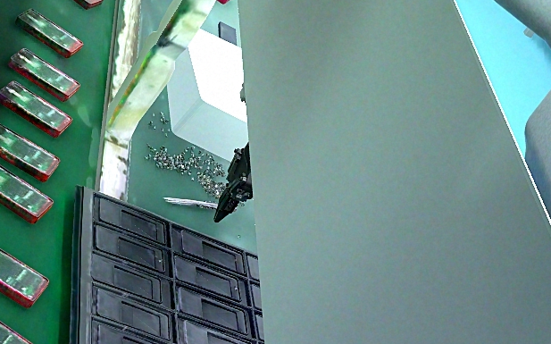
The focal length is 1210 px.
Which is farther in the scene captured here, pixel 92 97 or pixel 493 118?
pixel 92 97

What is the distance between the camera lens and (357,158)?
103.8 centimetres

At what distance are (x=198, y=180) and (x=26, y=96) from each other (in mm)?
315

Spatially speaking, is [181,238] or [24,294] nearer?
[24,294]

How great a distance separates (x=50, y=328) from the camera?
5.182ft

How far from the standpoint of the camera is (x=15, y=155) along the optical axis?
181.7cm

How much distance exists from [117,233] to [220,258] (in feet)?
0.608

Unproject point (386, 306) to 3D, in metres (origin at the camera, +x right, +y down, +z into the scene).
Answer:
(0.080, 0.097, 0.878)

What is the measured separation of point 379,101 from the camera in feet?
3.428

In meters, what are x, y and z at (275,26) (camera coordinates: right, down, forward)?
(0.000, -0.172, 1.429)

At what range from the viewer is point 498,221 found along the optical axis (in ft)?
2.568

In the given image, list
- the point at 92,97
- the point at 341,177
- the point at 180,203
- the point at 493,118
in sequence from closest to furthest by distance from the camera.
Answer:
the point at 493,118 → the point at 341,177 → the point at 180,203 → the point at 92,97

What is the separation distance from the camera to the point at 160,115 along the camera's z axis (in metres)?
2.141

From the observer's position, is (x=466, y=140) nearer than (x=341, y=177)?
Yes

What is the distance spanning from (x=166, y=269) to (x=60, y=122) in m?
0.338

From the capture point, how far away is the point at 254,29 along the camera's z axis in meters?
1.509

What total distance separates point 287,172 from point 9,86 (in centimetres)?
90.3

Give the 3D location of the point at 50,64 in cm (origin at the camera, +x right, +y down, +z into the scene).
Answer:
(-38.7, -18.4, 208.2)

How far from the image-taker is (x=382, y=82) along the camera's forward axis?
3.467 ft

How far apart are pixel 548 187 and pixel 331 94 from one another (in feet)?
1.802

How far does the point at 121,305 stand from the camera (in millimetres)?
1650

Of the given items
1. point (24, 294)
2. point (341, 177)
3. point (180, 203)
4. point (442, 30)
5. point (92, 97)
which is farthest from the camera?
point (92, 97)

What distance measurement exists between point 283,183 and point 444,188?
1.087 feet
